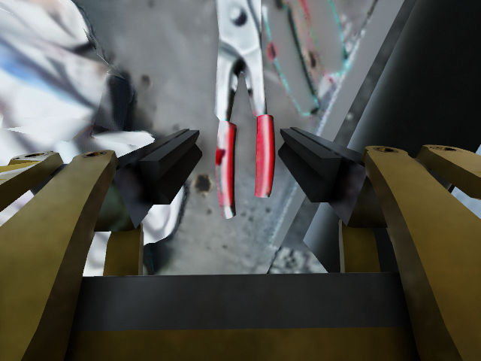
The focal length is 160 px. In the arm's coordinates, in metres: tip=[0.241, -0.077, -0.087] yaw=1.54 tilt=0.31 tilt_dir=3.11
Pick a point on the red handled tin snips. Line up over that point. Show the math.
Red handled tin snips: at (245, 25)
Going straight down, the gripper lands at: (239, 141)
Gap right in the picture ≈ 0.006 m
Gap up in the picture ≈ 0.079 m
Picture right, in the arm's axes = (cos(yaw), sin(yaw)) = (cos(1.54), sin(1.54)) = (0.031, 1.000)
Picture up, in the arm's axes = (-sin(yaw), cos(yaw)) = (-1.000, 0.031)
Move = gap right × picture right + gap up × picture up = 0.006 × (0.031, 1.000) + 0.079 × (-1.000, 0.031) = (-0.079, 0.008) m
Target = tip + move = (0.241, -0.077) + (-0.079, 0.008) = (0.162, -0.069) m
Distance to move = √((-0.079)² + 0.008²) = 0.079 m
Lined up to begin with (within 0.02 m)? 0.079 ≥ 0.02, so no
